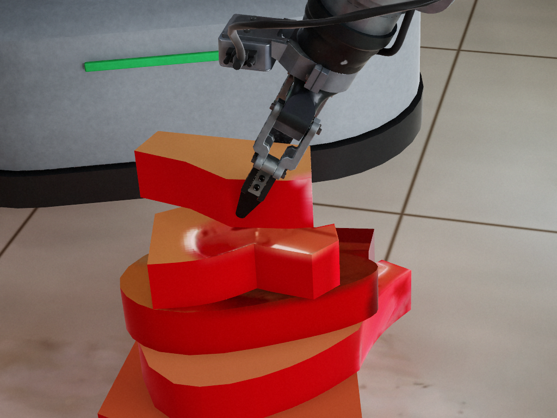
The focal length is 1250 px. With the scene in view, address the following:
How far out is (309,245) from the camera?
1.03 metres

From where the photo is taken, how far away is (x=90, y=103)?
50.60 inches

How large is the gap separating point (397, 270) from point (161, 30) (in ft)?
1.13

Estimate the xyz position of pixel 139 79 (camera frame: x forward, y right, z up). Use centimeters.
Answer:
(127.5, -14.2, 13.3)

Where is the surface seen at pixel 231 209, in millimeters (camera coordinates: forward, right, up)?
(1012, -38, -1)

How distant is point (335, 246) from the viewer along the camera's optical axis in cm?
103.8

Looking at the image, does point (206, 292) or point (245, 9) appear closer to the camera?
point (206, 292)

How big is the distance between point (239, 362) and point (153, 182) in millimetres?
168

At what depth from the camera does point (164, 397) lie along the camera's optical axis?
1.06m

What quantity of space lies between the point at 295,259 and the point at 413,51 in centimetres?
42.7

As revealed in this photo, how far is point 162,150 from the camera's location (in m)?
1.04

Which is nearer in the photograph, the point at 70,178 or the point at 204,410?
the point at 204,410

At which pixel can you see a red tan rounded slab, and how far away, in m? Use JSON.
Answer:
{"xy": [279, 389], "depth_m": 1.058}

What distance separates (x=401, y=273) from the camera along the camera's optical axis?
3.773ft

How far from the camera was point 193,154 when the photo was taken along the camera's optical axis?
1.03 metres

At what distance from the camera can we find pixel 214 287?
3.422ft

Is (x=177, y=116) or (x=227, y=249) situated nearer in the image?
(x=227, y=249)

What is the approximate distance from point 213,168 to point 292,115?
0.350 feet
